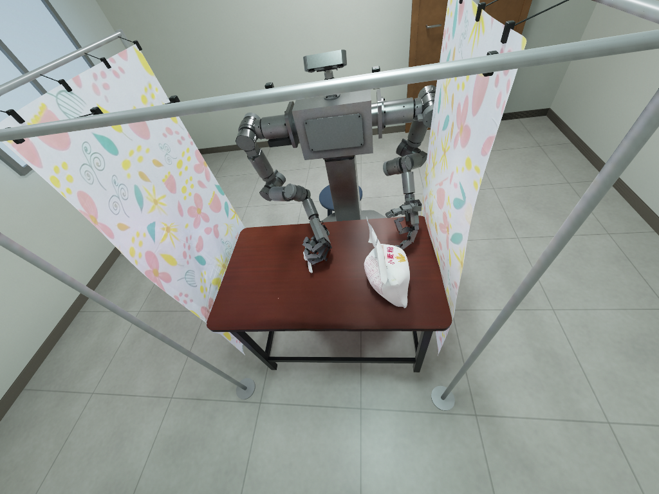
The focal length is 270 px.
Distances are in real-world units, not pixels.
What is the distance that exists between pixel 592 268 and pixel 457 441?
1.48m

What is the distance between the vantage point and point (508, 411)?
4.601 ft

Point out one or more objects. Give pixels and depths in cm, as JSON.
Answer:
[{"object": "white flour bag", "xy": [396, 272], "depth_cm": 97.9}]

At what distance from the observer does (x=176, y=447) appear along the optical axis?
60.54 inches

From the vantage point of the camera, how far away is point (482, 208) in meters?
2.32

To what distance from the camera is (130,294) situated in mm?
2328

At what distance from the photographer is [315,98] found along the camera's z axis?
3.684ft

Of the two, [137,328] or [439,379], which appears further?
[137,328]

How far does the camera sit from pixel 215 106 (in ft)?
1.10

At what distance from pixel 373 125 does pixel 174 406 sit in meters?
1.98

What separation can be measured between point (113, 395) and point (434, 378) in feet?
6.75

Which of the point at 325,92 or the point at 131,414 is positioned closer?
the point at 325,92

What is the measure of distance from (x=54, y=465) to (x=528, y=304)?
119.45 inches

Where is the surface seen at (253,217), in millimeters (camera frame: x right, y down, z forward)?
(-773, -303, 2735)

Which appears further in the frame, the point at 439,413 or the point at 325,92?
the point at 439,413

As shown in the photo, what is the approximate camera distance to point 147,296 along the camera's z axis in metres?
2.28

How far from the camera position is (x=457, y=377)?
1143 mm

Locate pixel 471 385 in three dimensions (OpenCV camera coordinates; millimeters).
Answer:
(790, 772, 1502)
